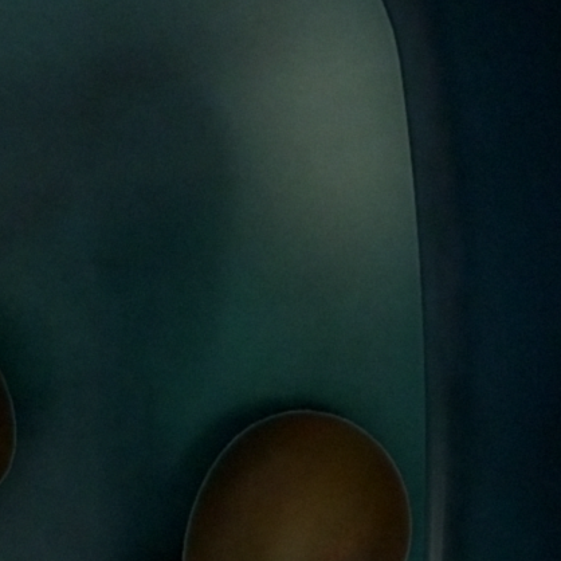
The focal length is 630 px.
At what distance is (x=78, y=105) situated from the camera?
0.092 metres

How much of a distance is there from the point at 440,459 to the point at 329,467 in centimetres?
3.2

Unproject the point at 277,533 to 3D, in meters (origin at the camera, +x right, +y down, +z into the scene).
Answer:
(0.000, 0.035, 0.082)

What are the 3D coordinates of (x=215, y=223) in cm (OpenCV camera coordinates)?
(-1.0, -0.9, 9.8)

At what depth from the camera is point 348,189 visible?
0.099 meters

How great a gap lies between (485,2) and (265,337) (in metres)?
0.062

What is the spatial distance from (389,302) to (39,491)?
70mm

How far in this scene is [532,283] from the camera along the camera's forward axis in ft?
0.276

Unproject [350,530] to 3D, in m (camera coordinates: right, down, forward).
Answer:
(0.011, 0.035, 0.085)

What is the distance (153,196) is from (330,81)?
3.3cm

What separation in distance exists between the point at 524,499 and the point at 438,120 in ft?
0.201

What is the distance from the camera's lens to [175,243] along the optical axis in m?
0.098

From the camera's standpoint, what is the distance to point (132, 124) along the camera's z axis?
93 millimetres

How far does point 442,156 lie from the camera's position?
98 millimetres

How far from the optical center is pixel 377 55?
0.096 metres

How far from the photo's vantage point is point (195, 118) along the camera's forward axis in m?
0.094

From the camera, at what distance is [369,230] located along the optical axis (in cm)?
10.1

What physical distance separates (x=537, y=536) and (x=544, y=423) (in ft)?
0.063
